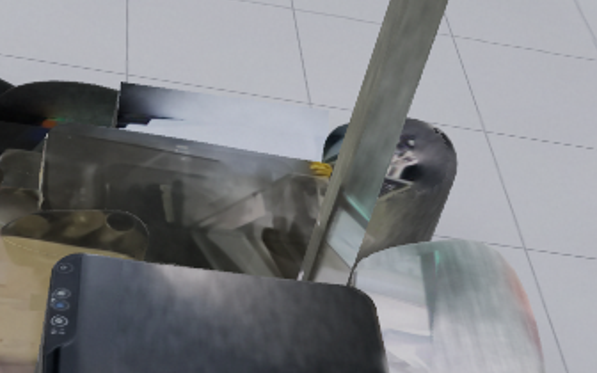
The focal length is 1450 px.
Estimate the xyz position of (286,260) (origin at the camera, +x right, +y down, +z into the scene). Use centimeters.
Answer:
(-1.9, 11.7, 230.6)

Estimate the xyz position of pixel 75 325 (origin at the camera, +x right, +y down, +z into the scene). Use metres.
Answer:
(-0.211, 0.132, 1.366)

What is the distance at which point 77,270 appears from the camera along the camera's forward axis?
4.685 ft

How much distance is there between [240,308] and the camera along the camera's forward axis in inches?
57.05

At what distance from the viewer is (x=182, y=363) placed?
1.367 m

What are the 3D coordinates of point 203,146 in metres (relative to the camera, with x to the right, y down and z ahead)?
(-0.159, -0.067, 2.411)

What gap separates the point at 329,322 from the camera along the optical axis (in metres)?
1.466

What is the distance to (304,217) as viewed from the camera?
2.338 metres

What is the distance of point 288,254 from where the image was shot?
90.51 inches

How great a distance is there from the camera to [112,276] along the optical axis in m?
1.436

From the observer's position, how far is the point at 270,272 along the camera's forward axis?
2.318m

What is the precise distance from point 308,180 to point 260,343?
101.9cm

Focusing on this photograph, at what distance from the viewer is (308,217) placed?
2.340 metres
